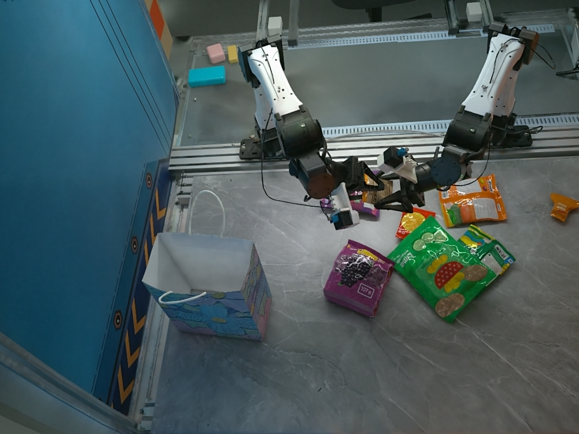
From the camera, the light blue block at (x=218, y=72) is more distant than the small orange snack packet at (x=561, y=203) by forty-one centimetres.
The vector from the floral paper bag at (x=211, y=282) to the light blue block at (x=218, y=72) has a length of seventy-seven centimetres.
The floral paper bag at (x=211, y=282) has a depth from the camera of one hundred thirty-five centimetres.
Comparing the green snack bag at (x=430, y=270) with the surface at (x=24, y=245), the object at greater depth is the green snack bag at (x=430, y=270).
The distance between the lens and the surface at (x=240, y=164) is one hundred sixty-two centimetres.
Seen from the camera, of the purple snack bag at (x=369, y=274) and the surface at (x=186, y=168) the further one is the surface at (x=186, y=168).
